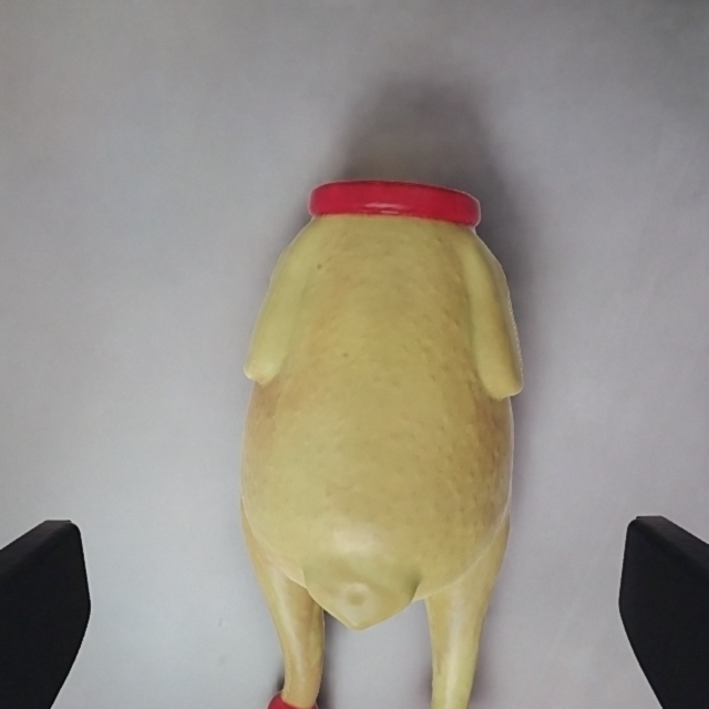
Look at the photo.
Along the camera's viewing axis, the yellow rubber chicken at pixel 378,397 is 180 mm out.
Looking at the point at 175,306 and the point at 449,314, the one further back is the point at 175,306.
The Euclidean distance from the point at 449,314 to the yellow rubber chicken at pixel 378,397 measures 31 mm.
